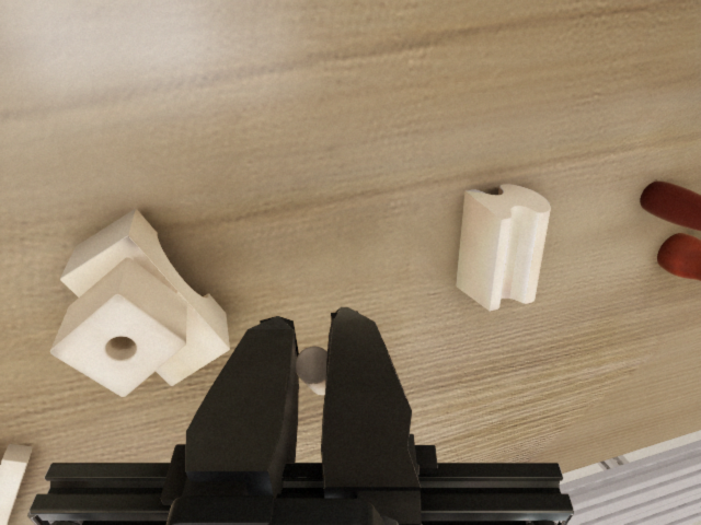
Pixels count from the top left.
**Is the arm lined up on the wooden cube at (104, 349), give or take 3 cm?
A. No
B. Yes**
A.

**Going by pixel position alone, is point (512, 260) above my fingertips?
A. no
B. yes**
B.

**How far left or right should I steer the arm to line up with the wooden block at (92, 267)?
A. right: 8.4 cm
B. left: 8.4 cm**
B.

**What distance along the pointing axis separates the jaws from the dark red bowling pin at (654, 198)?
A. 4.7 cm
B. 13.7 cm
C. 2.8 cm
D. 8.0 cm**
B.

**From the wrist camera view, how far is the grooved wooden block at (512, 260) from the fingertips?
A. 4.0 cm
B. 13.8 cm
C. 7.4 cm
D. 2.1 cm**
B.

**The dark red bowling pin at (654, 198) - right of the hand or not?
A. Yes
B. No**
A.

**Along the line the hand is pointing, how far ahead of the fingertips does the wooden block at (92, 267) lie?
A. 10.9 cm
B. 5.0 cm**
B.

